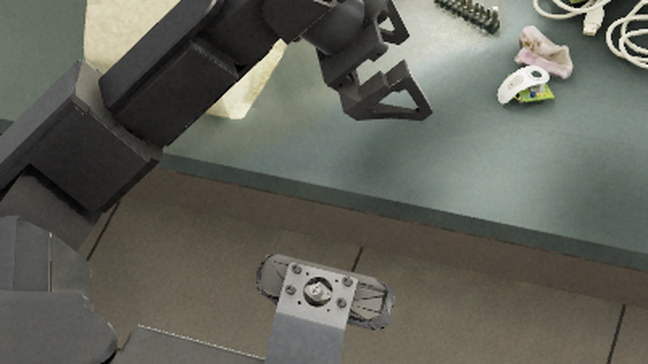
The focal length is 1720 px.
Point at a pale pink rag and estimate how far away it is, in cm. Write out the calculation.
Position in the image: (537, 44)
Edges: (519, 42), (572, 62)
Size in pixels = sqrt((572 - 519)**2 + (62 - 42)**2) = 57 px
Real size ~ 6.2 cm
Depth = focal length * real size / size in pixels = 1720 * 6.2 / 57 = 187.1 cm
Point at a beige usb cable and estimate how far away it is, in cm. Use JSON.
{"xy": [594, 15], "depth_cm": 181.8}
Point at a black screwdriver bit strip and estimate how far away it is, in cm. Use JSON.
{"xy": [456, 0], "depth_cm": 184.6}
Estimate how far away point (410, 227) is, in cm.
254.5
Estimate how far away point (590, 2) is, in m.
1.837
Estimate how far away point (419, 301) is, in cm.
253.8
